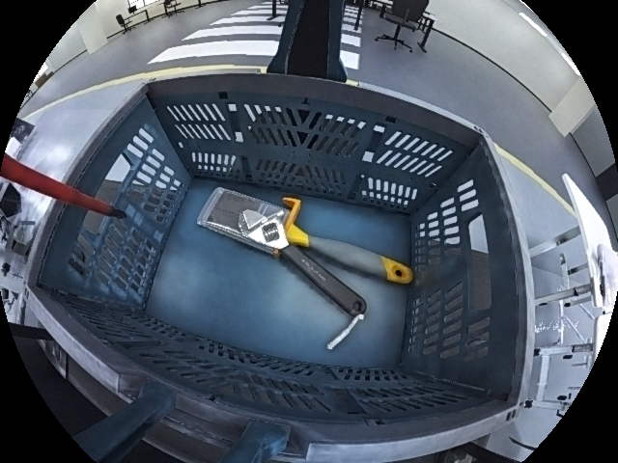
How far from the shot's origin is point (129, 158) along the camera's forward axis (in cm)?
13.2

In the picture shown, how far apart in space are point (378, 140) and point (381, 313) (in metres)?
0.166

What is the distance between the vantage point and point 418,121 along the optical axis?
129 mm

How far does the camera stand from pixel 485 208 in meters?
0.115

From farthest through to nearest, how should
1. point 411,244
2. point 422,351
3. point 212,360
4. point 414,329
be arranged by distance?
point 411,244
point 414,329
point 422,351
point 212,360

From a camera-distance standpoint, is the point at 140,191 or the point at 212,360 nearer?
the point at 212,360

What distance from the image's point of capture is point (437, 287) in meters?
0.158

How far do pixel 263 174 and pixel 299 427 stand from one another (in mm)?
897

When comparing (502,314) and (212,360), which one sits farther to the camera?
(212,360)

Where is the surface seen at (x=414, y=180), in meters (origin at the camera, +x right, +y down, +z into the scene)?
(0.104, -0.050, 0.192)

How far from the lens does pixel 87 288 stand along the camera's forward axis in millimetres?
101

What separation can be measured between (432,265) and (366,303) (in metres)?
0.075

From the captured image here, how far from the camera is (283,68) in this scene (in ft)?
0.377

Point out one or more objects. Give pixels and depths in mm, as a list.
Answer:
- basket (185, 266): 205 mm

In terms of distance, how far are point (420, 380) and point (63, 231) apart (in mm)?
282

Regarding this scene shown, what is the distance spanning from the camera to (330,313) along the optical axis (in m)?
0.200

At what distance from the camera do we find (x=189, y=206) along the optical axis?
0.762 ft

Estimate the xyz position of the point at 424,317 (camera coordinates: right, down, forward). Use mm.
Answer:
(104, 78, 166)
